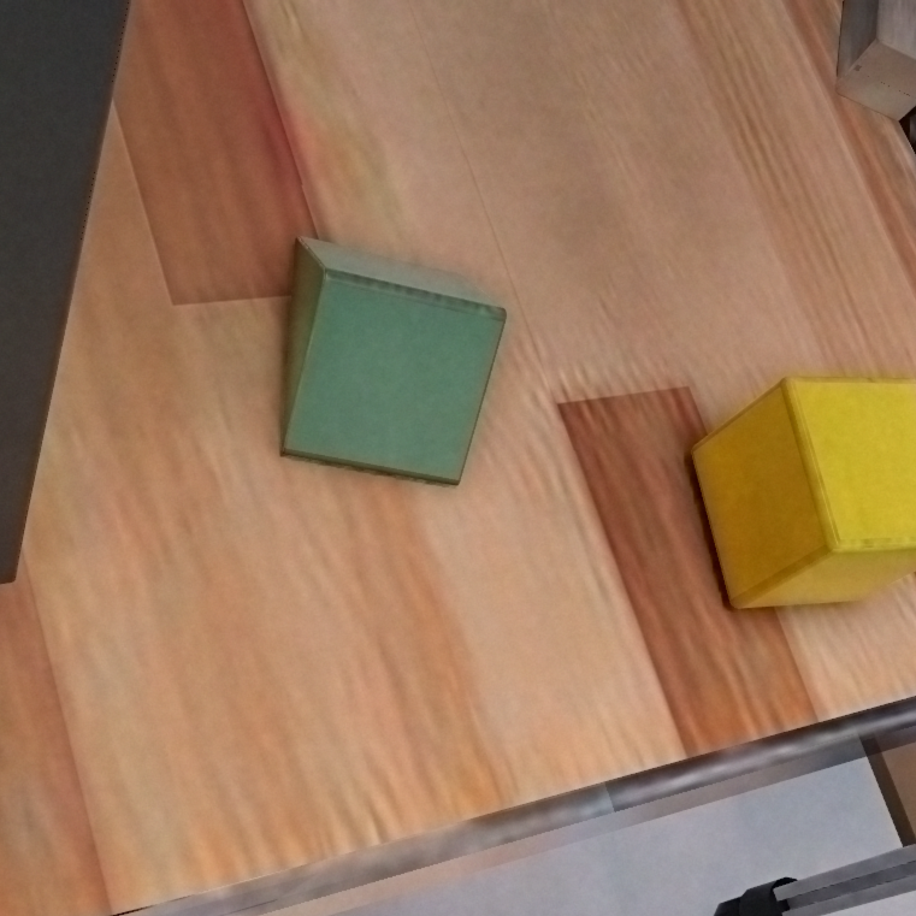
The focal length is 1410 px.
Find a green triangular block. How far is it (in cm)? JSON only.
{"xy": [388, 350], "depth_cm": 21.2}
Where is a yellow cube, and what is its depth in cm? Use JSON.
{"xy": [782, 519], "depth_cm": 22.0}
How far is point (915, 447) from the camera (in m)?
0.224
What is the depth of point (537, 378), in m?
0.239
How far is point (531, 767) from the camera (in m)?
0.212
